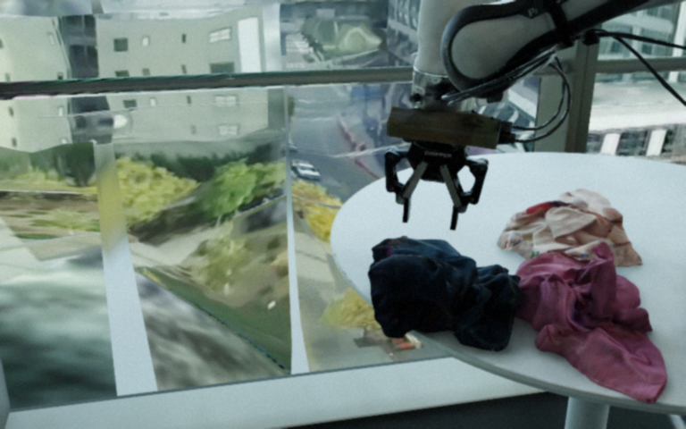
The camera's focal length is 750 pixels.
Seen from the camera, pixel <364, 239> lies at a depth of 1312 mm.
Taking depth into account, the dark blue cloth at <439, 273> and the pink cloth at <604, 317> are 237 mm apart.
Pixel <581, 270> has a depth from the camera of 1087 mm.
